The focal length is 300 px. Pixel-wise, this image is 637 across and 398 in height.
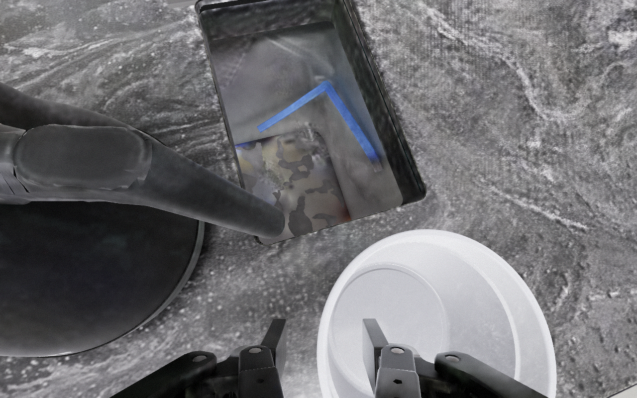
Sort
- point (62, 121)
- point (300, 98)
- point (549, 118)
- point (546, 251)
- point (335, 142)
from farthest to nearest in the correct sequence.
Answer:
point (335, 142), point (300, 98), point (549, 118), point (546, 251), point (62, 121)

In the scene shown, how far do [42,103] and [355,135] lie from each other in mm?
365

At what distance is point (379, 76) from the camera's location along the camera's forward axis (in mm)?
273

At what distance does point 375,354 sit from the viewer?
0.393ft

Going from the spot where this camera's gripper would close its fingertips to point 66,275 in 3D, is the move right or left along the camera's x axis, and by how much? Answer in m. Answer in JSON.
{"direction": "left", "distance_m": 0.108}

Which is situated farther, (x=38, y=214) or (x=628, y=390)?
(x=628, y=390)

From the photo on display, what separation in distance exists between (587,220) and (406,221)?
0.527ft

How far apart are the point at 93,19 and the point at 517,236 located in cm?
40.2

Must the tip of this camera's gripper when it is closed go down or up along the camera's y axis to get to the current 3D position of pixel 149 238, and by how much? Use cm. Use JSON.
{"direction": "up", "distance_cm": 5.3}

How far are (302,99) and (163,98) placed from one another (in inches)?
9.29

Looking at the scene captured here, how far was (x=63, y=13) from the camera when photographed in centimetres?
25.4

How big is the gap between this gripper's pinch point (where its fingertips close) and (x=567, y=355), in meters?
0.20

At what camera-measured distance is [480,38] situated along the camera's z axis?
29.4 cm

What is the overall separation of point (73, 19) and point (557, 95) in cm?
44.3

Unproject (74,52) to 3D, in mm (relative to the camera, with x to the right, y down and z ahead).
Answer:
(-202, -121, 246)

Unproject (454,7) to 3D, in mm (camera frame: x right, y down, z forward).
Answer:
(137, -194, 300)

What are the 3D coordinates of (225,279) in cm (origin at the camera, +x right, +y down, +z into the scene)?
(-6.7, 5.8, 21.3)

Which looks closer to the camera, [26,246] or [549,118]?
[26,246]

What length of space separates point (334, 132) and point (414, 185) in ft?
1.21

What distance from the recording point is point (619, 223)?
0.841 feet

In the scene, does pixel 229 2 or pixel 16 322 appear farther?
pixel 229 2

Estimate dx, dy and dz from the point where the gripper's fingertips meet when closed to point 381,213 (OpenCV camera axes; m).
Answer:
(0.047, -0.062, 0.080)

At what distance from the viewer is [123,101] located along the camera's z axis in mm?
239

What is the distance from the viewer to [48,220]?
109mm

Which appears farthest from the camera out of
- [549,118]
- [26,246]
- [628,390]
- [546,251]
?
[628,390]

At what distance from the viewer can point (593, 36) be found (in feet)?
1.02

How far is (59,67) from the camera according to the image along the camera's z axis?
0.24m
